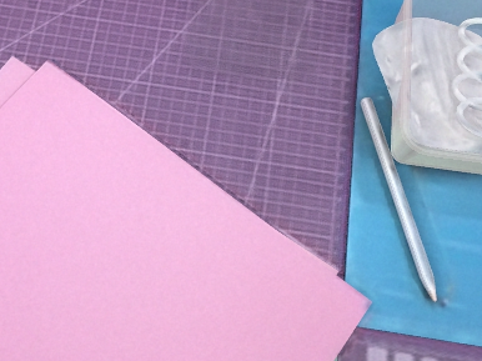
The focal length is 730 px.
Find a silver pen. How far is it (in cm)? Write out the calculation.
Location: (402, 207)
Endpoints: (383, 153), (435, 302)
Size in the image = √((435 − 383)² + (302 − 153)²) = 158 px
True size ≈ 11.1 cm
Distance from the camera = focal length × true size ÷ size in the image = 730 × 11.1 ÷ 158 = 51.3 cm
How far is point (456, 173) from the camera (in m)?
0.554
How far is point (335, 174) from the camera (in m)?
0.551
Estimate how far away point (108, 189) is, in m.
0.538
